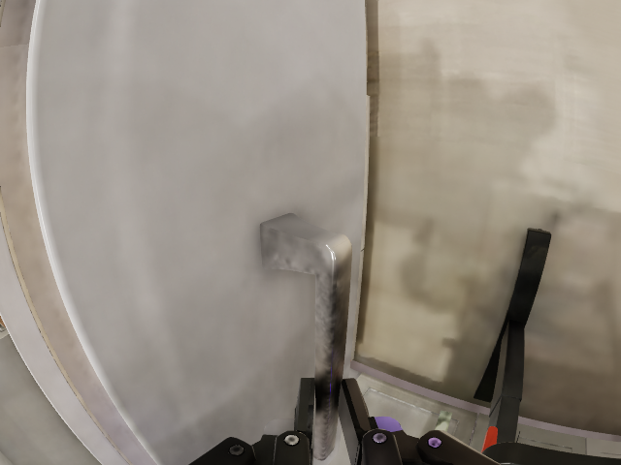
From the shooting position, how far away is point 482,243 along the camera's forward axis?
753mm

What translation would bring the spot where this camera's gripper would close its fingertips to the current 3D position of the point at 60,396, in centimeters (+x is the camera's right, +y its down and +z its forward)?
(-30.4, 11.6, 8.9)

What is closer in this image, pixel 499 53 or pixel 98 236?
pixel 98 236

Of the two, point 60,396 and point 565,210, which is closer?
point 60,396

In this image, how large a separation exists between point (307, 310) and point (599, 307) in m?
0.96

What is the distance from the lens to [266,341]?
0.400 feet

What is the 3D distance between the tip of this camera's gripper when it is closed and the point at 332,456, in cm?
21.0

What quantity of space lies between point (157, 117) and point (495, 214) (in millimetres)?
854

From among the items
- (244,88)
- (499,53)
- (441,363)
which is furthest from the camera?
(441,363)

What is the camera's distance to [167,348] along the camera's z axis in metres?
0.08

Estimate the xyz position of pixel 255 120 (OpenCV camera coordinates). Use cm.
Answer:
(-1.9, -3.8, 9.3)

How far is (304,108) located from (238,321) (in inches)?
3.48

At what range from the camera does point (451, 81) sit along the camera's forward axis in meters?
0.68

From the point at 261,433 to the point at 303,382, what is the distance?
0.05 meters

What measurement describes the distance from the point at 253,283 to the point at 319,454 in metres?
0.12

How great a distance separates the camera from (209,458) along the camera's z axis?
2.78 inches

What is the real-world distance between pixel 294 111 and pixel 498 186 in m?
0.78

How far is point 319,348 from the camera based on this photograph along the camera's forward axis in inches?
4.28

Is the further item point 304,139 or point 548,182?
point 548,182

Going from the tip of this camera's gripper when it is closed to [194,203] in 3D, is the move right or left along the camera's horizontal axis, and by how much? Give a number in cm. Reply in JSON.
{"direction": "left", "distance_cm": 4.2}

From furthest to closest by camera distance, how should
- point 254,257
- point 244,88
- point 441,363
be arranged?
point 441,363 → point 254,257 → point 244,88

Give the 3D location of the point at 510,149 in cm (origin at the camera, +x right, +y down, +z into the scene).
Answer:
(53.8, -22.3, 63.6)

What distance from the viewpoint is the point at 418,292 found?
92.0 cm

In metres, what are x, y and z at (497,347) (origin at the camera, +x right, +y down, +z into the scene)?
(0.557, 0.343, 0.703)

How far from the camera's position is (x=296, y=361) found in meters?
0.15

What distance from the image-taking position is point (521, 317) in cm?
64.5

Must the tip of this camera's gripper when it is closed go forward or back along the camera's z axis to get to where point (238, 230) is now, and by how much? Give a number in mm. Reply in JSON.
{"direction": "back", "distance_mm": 30}
